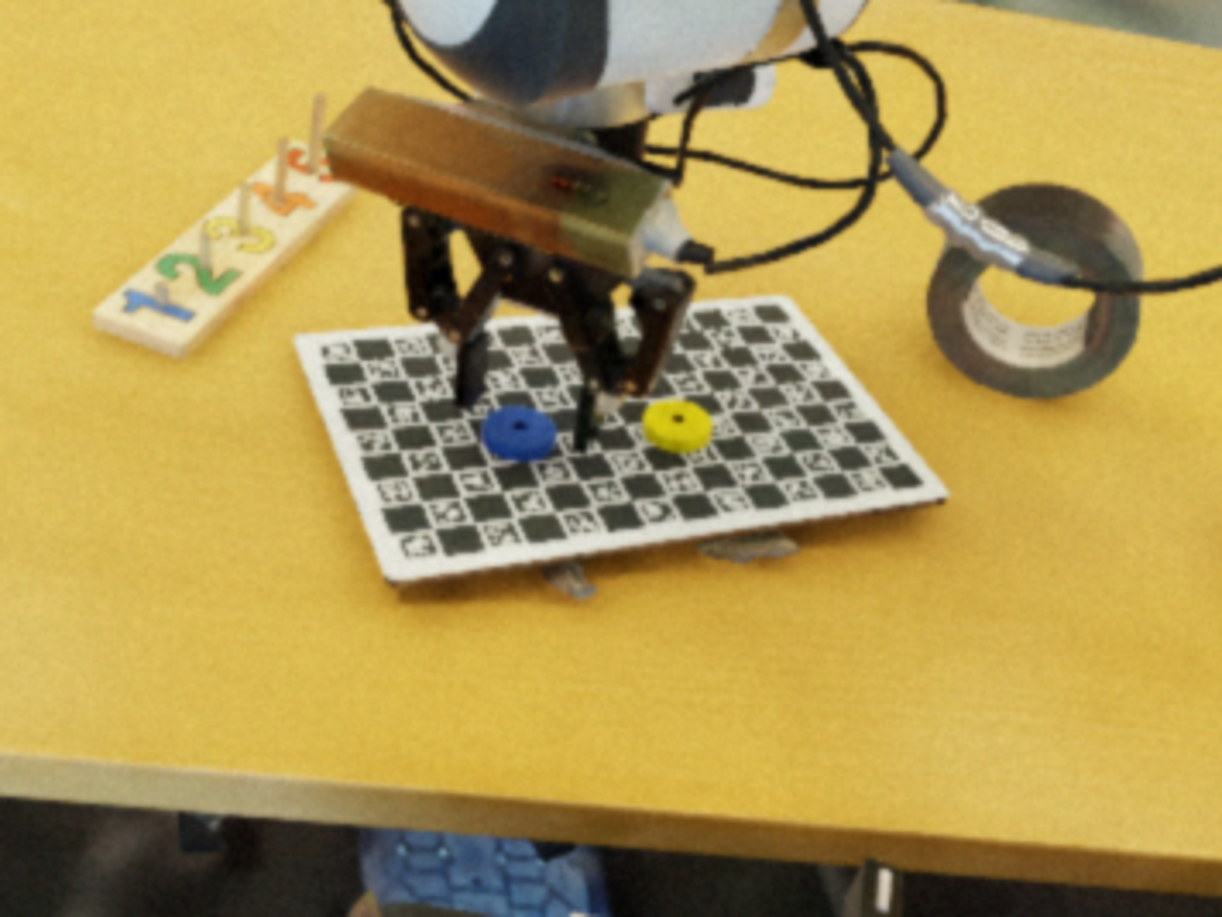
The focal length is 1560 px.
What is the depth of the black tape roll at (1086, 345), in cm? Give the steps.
True size ≈ 11.9 cm
Edges: (927, 302), (1123, 360)
Apparent size = √((1123 − 927)² + (360 − 302)²) = 204 px
Distance from the camera = focal length × true size / apparent size = 1560 × 11.9 / 204 = 91.0 cm
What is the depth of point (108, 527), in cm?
71.5
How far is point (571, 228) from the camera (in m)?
0.594
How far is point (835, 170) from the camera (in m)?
1.118
